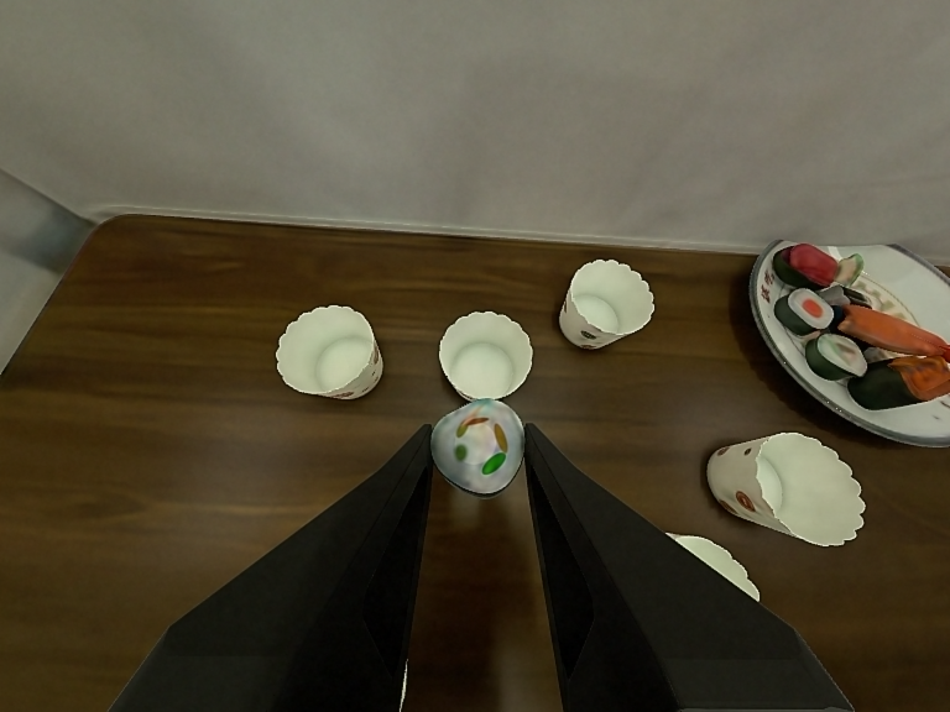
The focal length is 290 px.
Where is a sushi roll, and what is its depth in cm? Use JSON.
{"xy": [486, 448], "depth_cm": 10.4}
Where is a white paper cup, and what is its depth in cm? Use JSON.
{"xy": [807, 497], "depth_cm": 18.8}
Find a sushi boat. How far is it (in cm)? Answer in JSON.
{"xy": [891, 387], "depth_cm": 19.8}
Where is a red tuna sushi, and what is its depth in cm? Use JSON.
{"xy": [819, 272], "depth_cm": 23.5}
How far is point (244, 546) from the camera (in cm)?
18.3
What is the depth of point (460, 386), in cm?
21.9
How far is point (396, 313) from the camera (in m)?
0.244
